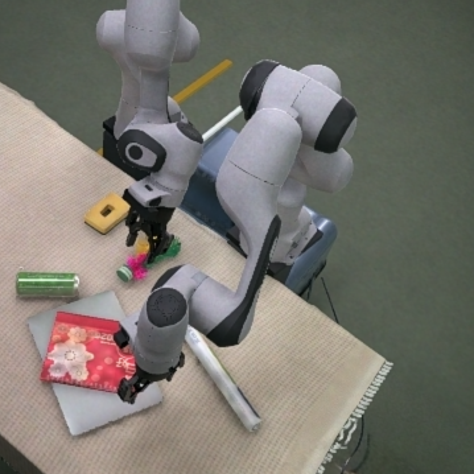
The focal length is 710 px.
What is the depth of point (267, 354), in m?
1.67
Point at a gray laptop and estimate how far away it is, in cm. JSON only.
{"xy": [81, 419], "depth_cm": 149.4}
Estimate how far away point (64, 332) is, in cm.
159.6
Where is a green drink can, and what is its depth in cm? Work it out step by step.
Pixel: (23, 283)
Opposite edges: (15, 284), (78, 284)
Apparent span = 78 - 15 = 63 px
Actual span ~ 14.3 cm
Depth = focal length * actual span / apparent span = 710 * 14.3 / 63 = 161.2 cm
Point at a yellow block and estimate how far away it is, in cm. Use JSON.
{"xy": [97, 221], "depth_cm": 179.1}
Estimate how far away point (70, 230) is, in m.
1.80
